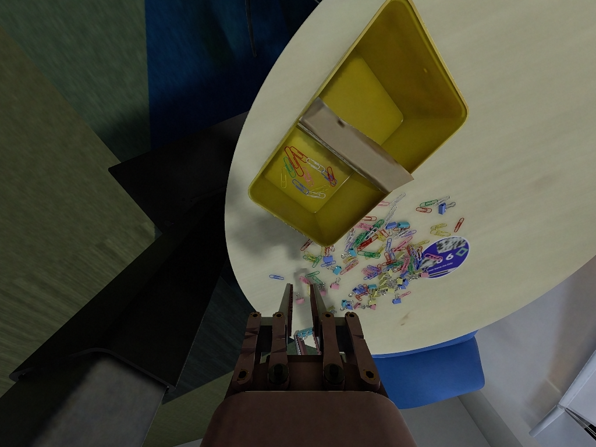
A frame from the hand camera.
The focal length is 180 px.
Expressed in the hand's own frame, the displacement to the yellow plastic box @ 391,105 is 5 inches to the right, 9 inches up and 3 inches forward.
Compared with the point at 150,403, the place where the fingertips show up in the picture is higher.
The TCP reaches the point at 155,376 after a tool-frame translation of 8 inches to the left, 5 inches down and 1 inch forward.
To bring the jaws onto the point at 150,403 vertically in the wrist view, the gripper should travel 6 inches down.
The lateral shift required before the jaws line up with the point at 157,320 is 9 inches to the left.
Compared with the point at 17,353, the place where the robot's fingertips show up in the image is higher.
